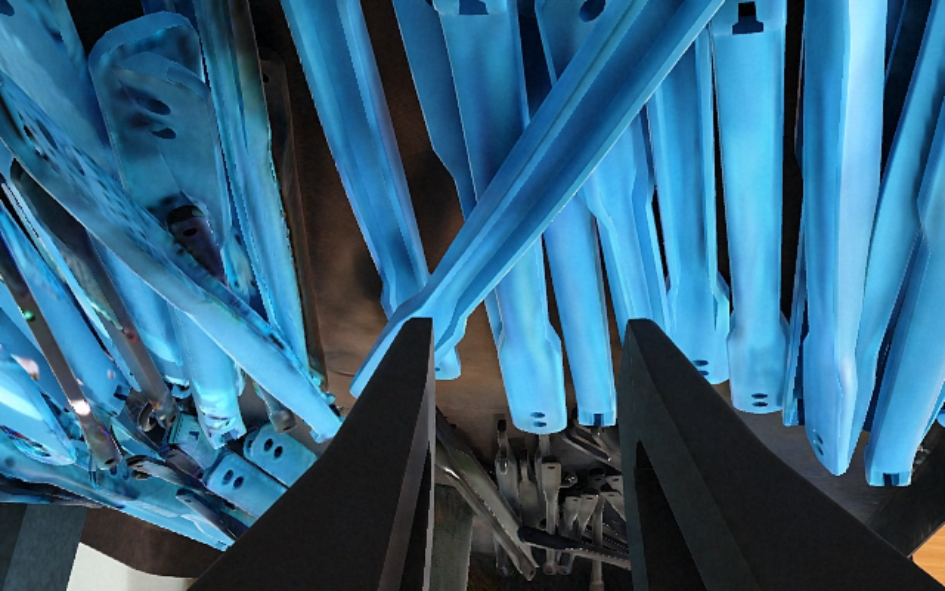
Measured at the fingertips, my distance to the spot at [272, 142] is 5.0 centimetres.
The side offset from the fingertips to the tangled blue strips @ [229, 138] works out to 3.8 centimetres left.
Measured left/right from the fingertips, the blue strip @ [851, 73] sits 3.5 centimetres right.
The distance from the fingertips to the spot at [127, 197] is 5.2 centimetres.
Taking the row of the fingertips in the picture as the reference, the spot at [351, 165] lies above it.
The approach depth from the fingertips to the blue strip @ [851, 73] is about 1.0 centimetres.
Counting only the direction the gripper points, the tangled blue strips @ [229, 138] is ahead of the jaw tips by 2.1 centimetres.
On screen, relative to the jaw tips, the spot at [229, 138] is higher.
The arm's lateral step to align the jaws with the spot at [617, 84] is 0.9 centimetres right.
